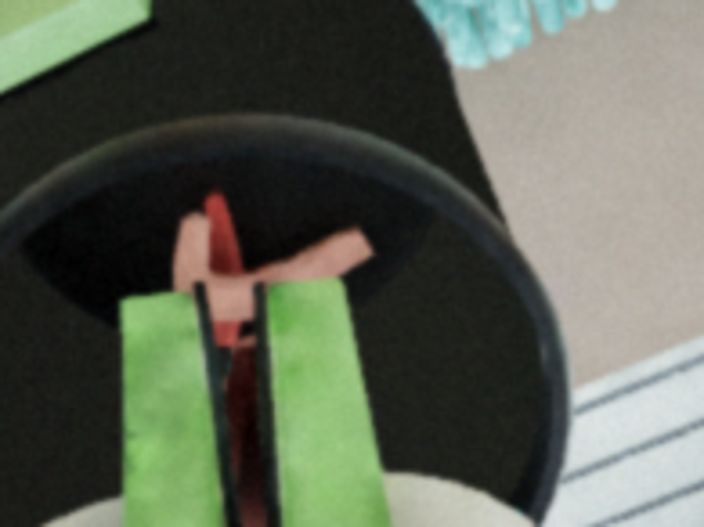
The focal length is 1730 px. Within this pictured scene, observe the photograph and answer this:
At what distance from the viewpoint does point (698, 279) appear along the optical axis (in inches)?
22.03

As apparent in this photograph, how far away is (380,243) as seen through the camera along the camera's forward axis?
30.0 centimetres

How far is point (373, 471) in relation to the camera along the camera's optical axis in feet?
0.440

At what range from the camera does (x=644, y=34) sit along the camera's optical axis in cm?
51.9

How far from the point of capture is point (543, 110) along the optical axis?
0.526m

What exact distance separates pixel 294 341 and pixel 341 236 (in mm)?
145

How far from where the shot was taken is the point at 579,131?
0.531m

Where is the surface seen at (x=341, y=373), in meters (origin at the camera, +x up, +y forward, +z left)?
(-0.009, 0.144, 0.001)

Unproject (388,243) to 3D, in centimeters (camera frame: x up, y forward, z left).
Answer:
(0.3, 30.0, -0.6)

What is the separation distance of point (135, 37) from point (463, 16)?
0.237 metres

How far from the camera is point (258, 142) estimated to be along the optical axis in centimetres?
19.2

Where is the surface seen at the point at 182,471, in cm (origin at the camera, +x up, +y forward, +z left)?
(-1.6, 13.5, 1.3)

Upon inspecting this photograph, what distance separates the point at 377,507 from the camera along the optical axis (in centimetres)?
13.1

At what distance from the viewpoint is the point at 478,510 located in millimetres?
133
